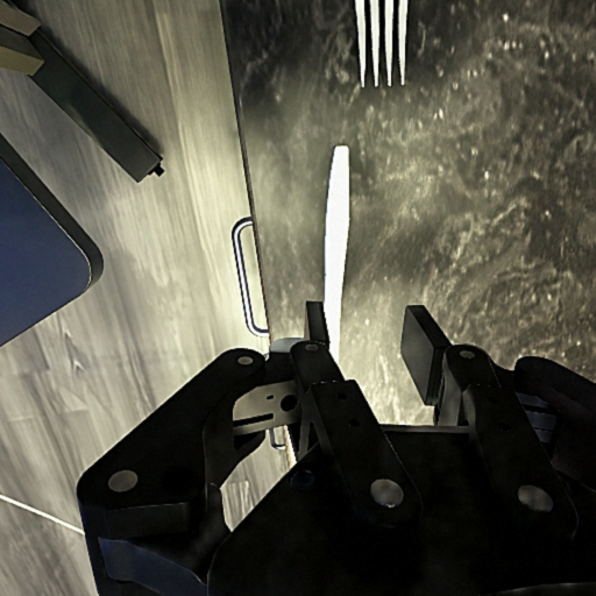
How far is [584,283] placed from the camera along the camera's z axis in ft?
0.827

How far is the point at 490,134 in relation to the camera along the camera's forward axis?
0.697 ft

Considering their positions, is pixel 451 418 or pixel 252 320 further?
pixel 252 320

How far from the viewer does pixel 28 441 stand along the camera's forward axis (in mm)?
1220

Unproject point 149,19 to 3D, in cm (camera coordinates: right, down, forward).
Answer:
(-30.7, -57.7, 88.6)

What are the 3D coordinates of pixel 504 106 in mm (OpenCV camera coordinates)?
(100, -93, 208)

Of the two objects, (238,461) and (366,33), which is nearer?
(238,461)

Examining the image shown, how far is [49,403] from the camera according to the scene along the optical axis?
118.4cm

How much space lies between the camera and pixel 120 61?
90.6 cm

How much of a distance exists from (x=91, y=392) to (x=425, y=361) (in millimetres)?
1238

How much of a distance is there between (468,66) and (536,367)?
0.150 metres

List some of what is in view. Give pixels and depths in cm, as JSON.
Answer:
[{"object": "white plastic fork", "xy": [357, 11], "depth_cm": 18.2}, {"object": "white plastic knife", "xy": [334, 288], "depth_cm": 22.9}]

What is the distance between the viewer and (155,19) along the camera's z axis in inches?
34.92

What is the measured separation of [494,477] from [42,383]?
1.319m

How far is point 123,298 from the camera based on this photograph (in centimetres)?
110.0

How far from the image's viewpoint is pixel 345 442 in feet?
0.270

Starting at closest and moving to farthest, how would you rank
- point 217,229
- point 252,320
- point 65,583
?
1. point 252,320
2. point 217,229
3. point 65,583

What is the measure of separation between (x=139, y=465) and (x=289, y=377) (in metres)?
0.049
